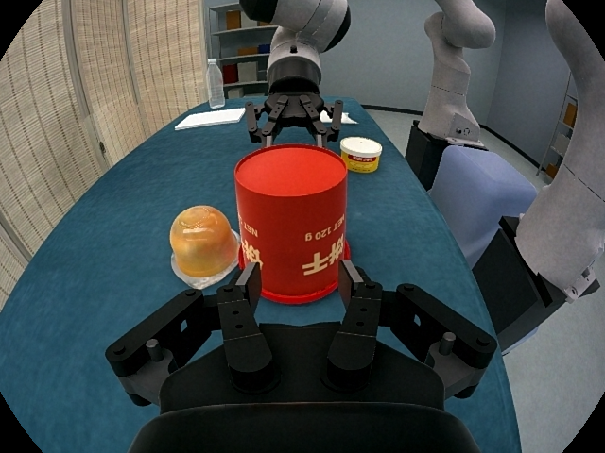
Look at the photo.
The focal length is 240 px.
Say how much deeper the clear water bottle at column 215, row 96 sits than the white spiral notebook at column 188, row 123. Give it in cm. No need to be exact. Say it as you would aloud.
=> Thirteen centimetres.
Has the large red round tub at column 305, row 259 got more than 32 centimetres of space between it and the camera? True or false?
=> False.
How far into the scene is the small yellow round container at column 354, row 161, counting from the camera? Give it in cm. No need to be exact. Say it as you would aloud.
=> Thirty-nine centimetres.
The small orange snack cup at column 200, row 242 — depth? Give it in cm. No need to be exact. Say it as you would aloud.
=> Twenty-two centimetres.
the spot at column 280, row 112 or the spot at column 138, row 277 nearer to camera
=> The spot at column 138, row 277.
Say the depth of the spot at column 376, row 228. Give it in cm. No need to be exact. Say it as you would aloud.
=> Twenty-nine centimetres.
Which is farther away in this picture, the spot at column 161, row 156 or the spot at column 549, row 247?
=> The spot at column 161, row 156.
